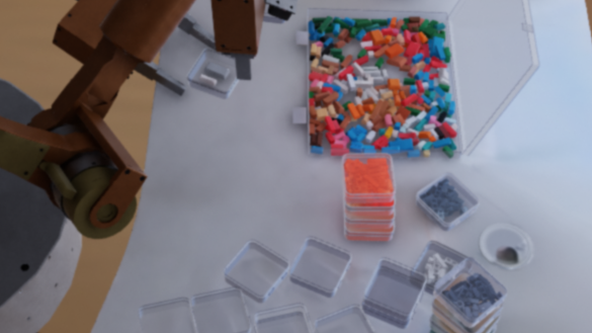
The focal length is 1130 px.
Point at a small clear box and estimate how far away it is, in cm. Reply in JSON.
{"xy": [444, 203], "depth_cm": 128.4}
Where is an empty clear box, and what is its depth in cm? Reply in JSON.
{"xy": [386, 286], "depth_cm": 119.4}
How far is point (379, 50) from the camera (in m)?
1.426
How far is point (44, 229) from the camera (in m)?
1.712
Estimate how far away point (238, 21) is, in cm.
114.5
